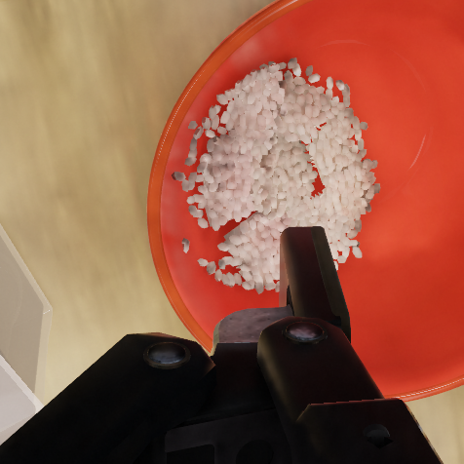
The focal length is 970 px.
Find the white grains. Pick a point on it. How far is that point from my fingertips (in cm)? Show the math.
Where the fingertips would meet: at (406, 277), depth ~ 17.3 cm
White grains: at (258, 104), depth ~ 24.6 cm
Forward = object depth - fingertip depth = 24.6 - 17.3 = 7.3 cm
Right of the fingertips ~ -2.2 cm
Down from the fingertips ~ -3.5 cm
Total distance = sqrt(forward**2 + right**2 + down**2) = sqrt(7.3**2 + (-2.2)**2 + (-3.5)**2) = 8.4 cm
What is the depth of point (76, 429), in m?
0.107
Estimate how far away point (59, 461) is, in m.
0.101
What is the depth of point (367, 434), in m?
0.098
